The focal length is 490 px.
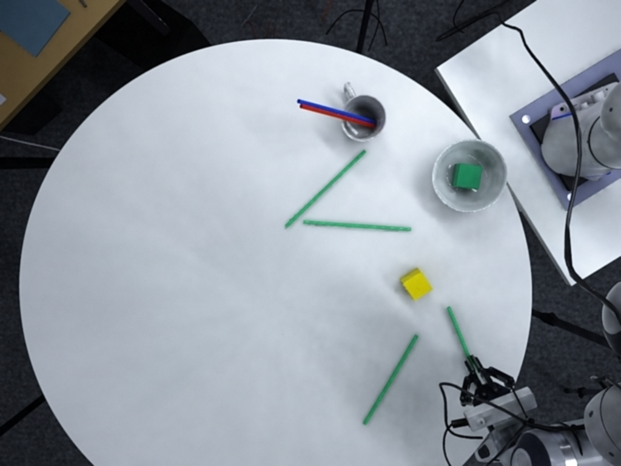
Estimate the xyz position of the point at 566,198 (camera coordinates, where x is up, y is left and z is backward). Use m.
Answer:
(0.076, -0.572, -1.092)

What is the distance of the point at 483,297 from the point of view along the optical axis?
1.13 metres

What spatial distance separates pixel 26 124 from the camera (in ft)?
5.68

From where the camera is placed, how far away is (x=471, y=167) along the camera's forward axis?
1.04 meters

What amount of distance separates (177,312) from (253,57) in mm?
607

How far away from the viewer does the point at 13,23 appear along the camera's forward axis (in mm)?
1078

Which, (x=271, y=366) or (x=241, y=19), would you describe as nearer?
(x=271, y=366)

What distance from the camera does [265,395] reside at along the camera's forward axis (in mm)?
1170

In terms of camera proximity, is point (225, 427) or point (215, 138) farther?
point (225, 427)

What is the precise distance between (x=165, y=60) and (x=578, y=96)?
3.524ft

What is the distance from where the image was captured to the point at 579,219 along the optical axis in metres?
1.11

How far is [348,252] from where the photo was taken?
1126 millimetres

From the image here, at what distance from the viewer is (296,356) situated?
115.7 centimetres

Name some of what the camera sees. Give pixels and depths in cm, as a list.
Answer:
- yellow block (419, 286): 108.0 cm
- green block (469, 172): 104.1 cm
- green straw (351, 164): 109.5 cm
- red straw (301, 105): 89.6 cm
- white bowl (481, 199): 107.0 cm

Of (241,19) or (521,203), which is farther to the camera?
(241,19)

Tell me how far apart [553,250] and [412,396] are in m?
0.47

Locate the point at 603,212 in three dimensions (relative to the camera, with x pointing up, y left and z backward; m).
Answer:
(0.047, -0.662, -1.106)

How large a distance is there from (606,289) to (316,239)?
135.1cm
